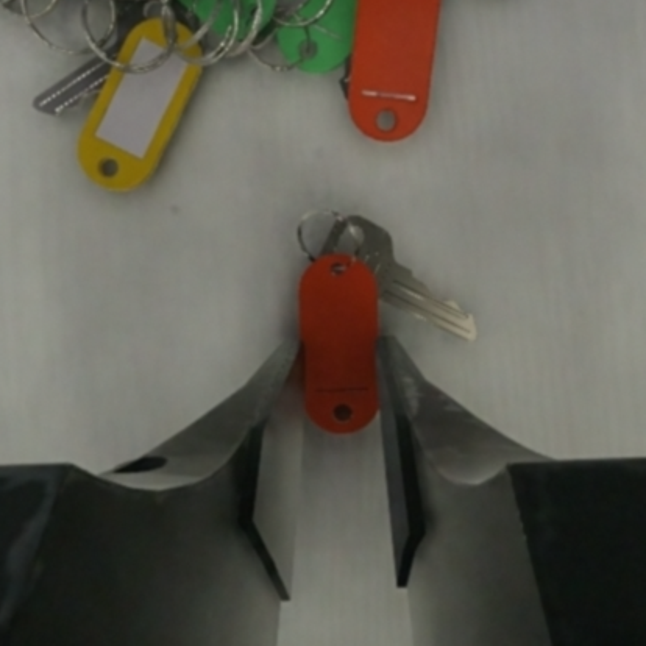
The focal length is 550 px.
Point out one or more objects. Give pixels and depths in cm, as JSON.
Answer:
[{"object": "red key tag", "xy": [323, 320], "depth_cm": 15.0}]

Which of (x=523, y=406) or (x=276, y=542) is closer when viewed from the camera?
(x=276, y=542)

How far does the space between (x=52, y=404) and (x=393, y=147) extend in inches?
4.80

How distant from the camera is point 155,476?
68 mm

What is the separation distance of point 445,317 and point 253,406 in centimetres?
7.1

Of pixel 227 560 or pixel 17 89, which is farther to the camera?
pixel 17 89

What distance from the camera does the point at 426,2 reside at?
13.6 cm

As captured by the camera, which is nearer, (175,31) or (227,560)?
(227,560)

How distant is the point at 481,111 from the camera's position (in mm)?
148

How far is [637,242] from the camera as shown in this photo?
5.82 inches

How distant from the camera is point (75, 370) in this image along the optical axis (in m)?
0.160

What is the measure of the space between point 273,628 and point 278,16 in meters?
0.148

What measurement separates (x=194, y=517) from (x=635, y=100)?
0.510 feet

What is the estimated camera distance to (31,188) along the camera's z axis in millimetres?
157

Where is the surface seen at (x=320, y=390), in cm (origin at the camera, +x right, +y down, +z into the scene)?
(0.0, 1.8, 15.3)

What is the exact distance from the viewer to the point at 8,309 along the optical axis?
0.160m

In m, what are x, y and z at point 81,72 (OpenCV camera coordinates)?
(-0.067, -0.070, 0.150)

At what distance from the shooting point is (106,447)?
161 mm
